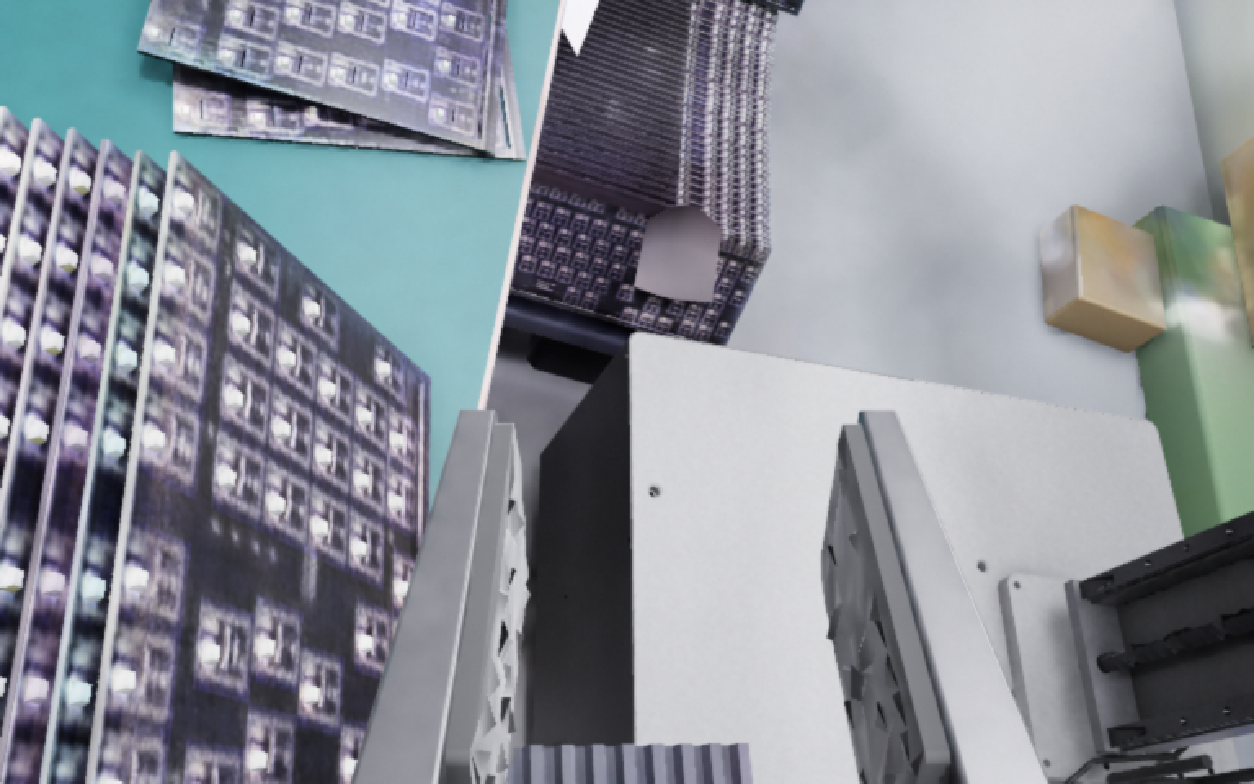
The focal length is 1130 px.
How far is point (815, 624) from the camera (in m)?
0.910
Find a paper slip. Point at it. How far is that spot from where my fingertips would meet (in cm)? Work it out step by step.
Where the fingertips would meet: pixel (675, 500), depth ≈ 13.1 cm
Paper slip: pixel (691, 252), depth ≈ 108.9 cm
Forward = object depth - fingertip depth = 108.9 - 13.1 = 95.8 cm
Right of the fingertips ≈ 5.7 cm
Down from the fingertips ≈ -14.7 cm
Total distance = √(forward² + right² + down²) = √(95.8² + 5.7² + (-14.7)²) = 97.1 cm
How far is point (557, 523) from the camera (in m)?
1.087
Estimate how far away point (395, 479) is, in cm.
32.5
